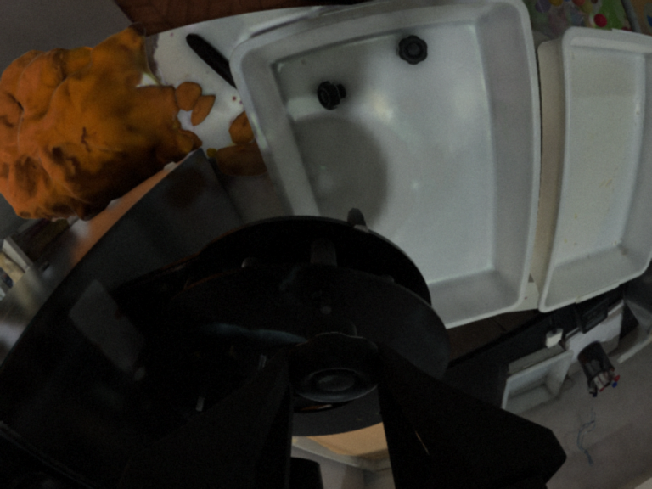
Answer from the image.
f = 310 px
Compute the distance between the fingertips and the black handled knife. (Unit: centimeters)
About 37.4 cm.
